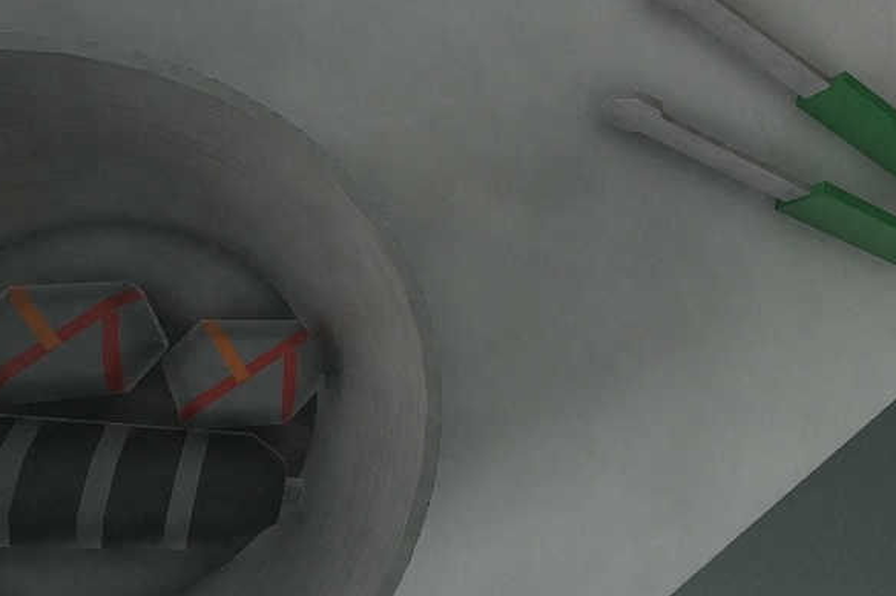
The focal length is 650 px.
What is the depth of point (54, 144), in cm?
11.4
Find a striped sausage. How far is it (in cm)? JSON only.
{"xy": [143, 484], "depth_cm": 11.9}
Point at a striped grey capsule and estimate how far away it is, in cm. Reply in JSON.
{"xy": [264, 354], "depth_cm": 13.1}
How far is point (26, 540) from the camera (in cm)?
11.5
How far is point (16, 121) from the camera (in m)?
0.106
